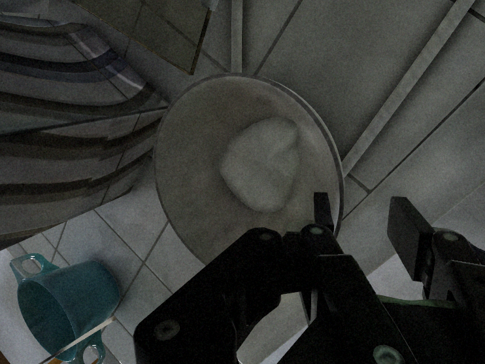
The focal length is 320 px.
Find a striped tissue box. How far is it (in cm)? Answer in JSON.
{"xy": [18, 140], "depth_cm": 16.8}
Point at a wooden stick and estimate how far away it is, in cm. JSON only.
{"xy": [97, 327], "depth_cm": 27.9}
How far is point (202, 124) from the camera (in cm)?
21.5
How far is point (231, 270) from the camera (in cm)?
9.5
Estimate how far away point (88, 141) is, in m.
0.212
